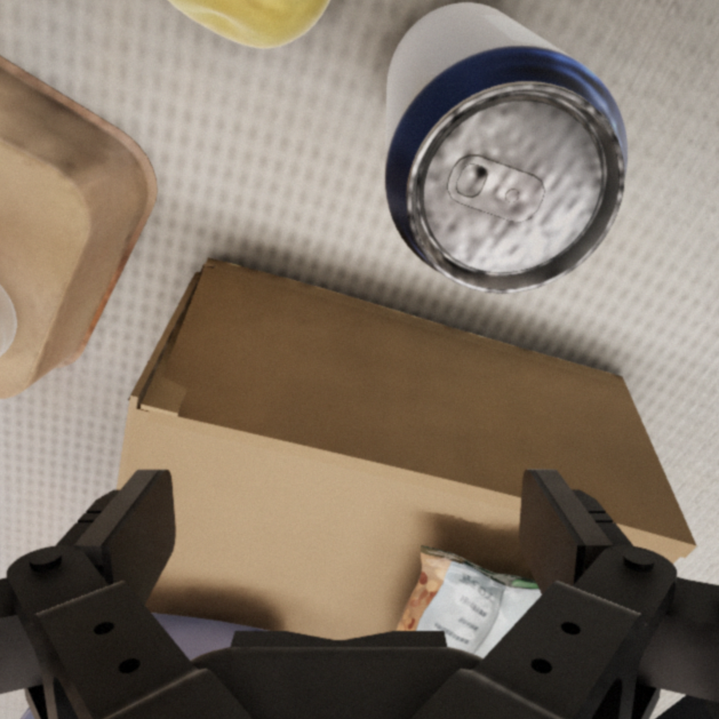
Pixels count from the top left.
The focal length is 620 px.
As the crow flies, the blue drink can @ column 545, row 158 to the surface at column 79, row 356 is 31.9 centimetres.
In camera coordinates, the blue drink can @ column 545, row 158 has a depth of 15.3 centimetres.
The estimated depth of the surface at column 260, row 654 from the camera is 8.5 centimetres.
The depth at the surface at column 319, row 401 is 27.2 centimetres.
